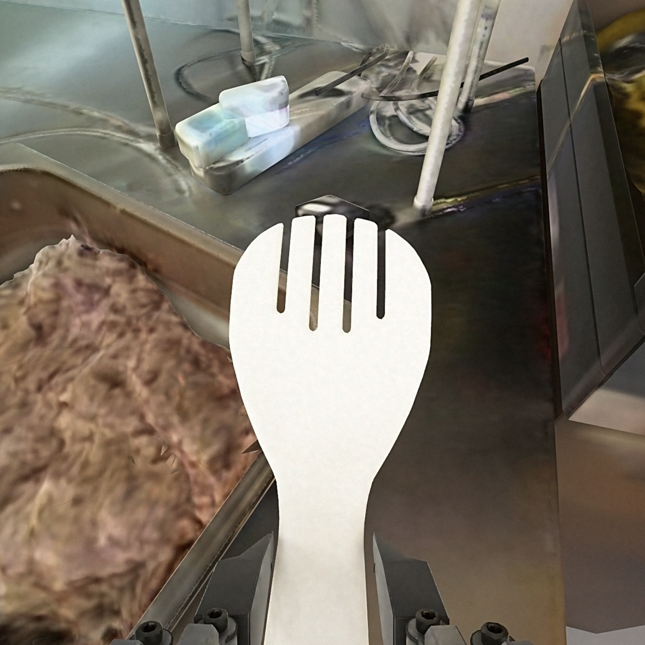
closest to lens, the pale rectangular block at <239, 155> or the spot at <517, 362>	The spot at <517, 362>.
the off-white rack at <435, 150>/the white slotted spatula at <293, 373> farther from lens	The off-white rack.
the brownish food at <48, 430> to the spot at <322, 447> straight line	202 mm.
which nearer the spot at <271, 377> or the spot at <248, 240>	The spot at <271, 377>.
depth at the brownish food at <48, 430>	302 mm.
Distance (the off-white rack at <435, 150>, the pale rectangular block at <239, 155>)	189 mm.
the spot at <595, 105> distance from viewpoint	410 mm.
